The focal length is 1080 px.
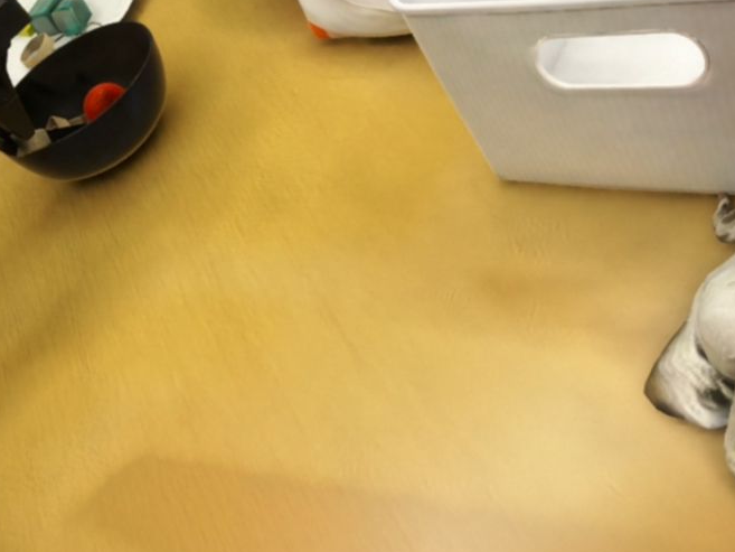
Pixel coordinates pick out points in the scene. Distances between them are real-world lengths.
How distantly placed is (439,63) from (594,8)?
0.395ft

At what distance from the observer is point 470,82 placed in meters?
0.658

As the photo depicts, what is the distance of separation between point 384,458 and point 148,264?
1.048ft

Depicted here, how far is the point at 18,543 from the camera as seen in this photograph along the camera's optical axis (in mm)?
723

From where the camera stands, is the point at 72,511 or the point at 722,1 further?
the point at 72,511

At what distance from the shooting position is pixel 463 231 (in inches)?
28.61

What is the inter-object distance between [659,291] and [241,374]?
0.933 ft

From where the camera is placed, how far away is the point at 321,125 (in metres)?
0.881

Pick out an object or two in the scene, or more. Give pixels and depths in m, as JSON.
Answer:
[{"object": "small green block", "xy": [73, 20], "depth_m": 1.174}]

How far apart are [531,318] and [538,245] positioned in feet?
0.193

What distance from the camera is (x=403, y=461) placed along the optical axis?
2.046 feet

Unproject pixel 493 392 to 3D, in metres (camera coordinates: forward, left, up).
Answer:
(0.627, -0.074, -0.068)

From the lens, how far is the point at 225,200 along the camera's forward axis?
34.39 inches

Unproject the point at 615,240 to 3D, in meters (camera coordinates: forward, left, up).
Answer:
(0.661, -0.152, 0.022)

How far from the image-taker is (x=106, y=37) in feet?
3.374

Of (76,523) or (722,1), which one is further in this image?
(76,523)

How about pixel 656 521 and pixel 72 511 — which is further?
pixel 72 511

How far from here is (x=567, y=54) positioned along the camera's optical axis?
79.7 cm
